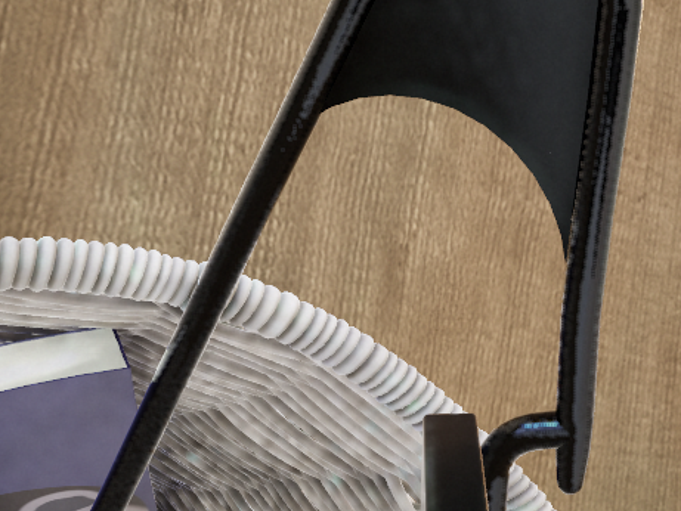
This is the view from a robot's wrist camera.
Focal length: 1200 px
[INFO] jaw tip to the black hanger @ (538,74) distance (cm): 6.3
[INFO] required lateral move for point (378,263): left
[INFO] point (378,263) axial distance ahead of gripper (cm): 35.5
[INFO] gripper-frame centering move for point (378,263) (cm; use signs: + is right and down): (-4.1, 7.0)
